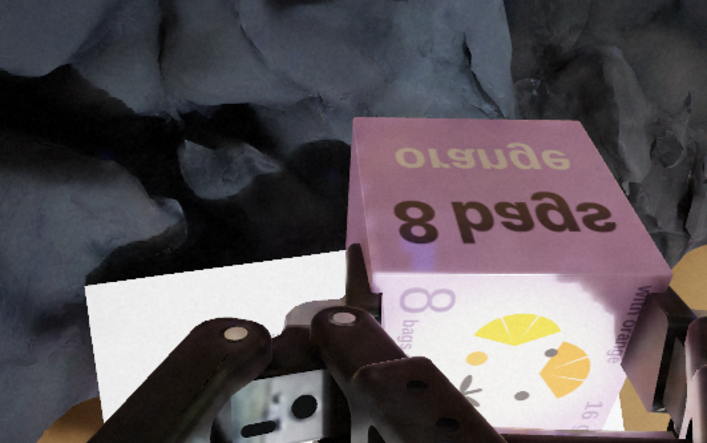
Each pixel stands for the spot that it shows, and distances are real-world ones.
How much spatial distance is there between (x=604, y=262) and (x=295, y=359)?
0.066 m

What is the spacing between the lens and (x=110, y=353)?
11.35 inches

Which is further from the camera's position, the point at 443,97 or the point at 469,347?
the point at 443,97

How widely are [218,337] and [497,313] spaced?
0.059 metres

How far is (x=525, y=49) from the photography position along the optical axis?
0.345 meters

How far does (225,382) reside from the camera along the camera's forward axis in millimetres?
105

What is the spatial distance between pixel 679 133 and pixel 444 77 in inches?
5.36

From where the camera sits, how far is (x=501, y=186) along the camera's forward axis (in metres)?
0.158

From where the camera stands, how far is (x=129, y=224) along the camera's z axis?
0.953 ft

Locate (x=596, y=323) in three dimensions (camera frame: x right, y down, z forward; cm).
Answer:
(5.2, 2.2, 14.4)

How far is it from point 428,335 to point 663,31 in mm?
252

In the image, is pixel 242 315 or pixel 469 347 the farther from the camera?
pixel 242 315

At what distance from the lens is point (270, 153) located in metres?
0.323

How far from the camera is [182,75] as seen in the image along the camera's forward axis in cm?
28.0

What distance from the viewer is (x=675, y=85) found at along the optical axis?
34.4 centimetres

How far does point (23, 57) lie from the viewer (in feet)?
0.874

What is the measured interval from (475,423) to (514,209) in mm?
73

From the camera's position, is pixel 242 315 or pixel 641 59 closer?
pixel 242 315

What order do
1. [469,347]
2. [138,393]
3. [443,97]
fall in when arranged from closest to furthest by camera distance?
1. [138,393]
2. [469,347]
3. [443,97]

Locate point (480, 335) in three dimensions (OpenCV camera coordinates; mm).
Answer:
(27, 25, 146)

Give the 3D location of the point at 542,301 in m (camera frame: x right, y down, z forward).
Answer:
(0.039, 0.016, 0.139)

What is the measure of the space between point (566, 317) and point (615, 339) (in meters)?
0.015

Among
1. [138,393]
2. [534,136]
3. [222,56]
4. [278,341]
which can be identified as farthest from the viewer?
[222,56]
